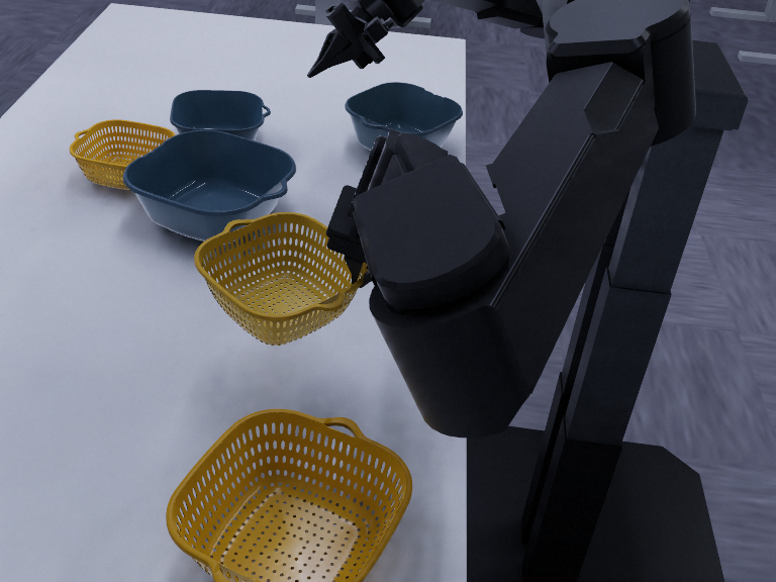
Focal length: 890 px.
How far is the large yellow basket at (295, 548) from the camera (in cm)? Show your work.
Physical size ≈ 22.0 cm
Edge pixels: (171, 495), (411, 495)
Size in pixels = 411 - 171 = 240 px
Distance = focal length × physical size / size in pixels = 890 × 22.0 / 240 = 81.6 cm
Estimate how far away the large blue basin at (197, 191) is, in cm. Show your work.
Physical size ≈ 22.6 cm
Edge pixels: (143, 207), (281, 149)
Size in pixels = √((281 - 143)² + (207 - 149)²) = 150 px
Distance = focal length × physical size / size in pixels = 890 × 22.6 / 150 = 134.1 cm
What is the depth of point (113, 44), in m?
1.803
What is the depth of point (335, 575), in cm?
83.5
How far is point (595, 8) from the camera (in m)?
0.774
